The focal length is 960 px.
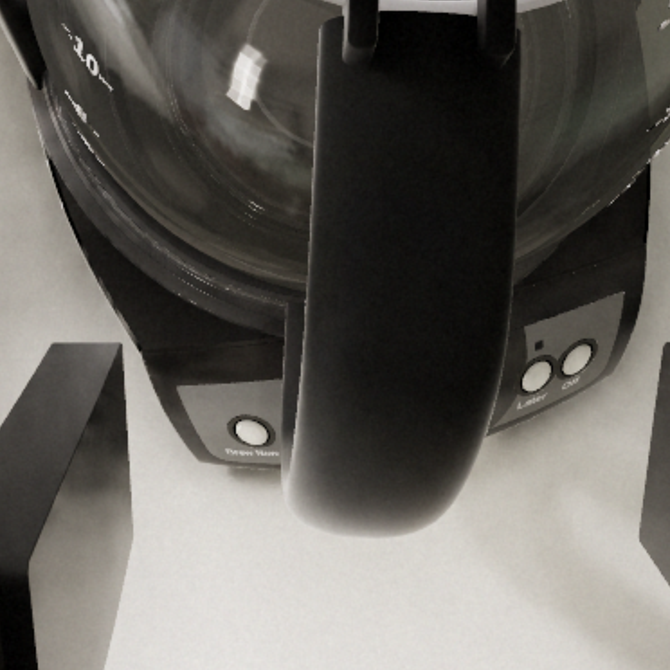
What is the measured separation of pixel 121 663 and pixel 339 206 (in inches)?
8.66

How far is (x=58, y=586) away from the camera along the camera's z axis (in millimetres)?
62

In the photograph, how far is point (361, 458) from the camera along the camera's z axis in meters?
0.141

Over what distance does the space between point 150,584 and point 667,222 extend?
20.5 cm

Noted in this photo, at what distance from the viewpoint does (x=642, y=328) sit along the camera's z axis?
0.317 meters

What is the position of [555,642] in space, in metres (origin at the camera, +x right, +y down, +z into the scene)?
(0.069, 0.096, 0.307)

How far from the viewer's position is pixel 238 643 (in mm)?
302

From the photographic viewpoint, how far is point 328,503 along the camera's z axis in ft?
0.505

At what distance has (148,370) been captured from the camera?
0.873 feet

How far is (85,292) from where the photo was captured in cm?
31.0

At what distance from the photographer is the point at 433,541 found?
1.011ft

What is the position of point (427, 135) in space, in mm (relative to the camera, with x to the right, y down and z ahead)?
(12, -27, 129)

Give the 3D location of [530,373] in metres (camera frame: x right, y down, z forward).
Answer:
(0.057, 0.011, 0.287)

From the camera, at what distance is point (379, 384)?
132 millimetres
